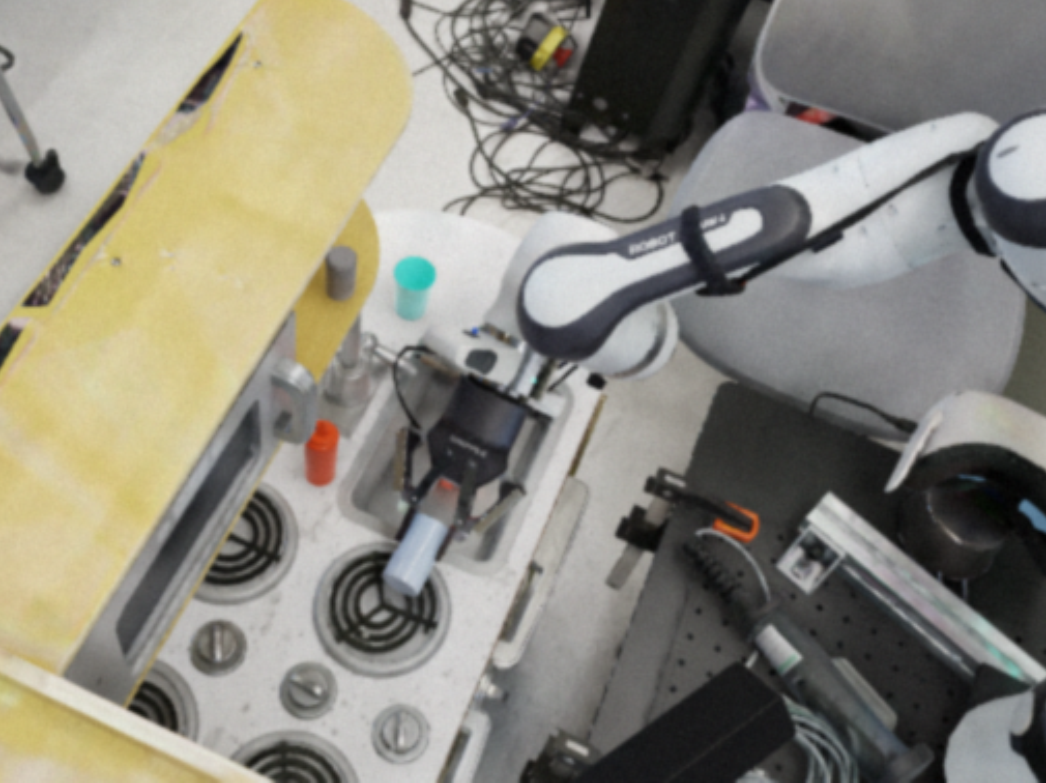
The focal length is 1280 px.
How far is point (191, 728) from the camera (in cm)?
115.6
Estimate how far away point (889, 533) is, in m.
1.209
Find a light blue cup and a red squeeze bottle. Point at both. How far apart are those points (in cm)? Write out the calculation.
Light blue cup: pixel (415, 572), depth ~ 119.7 cm
Red squeeze bottle: pixel (324, 456), depth ~ 125.9 cm
Gap across the image ~ 13.6 cm
Depth gap = 125.9 - 119.7 = 6.2 cm
Total distance = sqrt(gap across the image**2 + depth gap**2) = sqrt(13.6**2 + 6.2**2) = 14.9 cm
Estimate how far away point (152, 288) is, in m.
0.934
